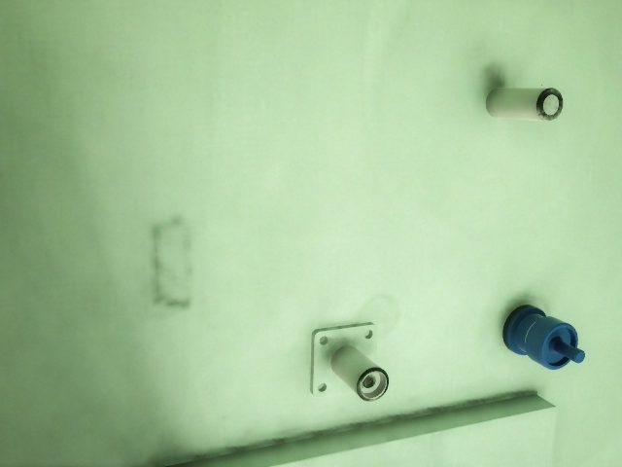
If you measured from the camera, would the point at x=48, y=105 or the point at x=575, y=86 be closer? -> the point at x=48, y=105
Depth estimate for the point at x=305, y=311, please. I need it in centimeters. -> 15.9 cm
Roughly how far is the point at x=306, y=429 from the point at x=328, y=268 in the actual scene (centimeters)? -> 4.2 cm
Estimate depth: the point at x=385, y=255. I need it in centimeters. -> 16.4 cm
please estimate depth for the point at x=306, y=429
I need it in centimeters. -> 16.6 cm
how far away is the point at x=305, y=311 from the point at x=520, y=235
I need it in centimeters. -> 6.5 cm
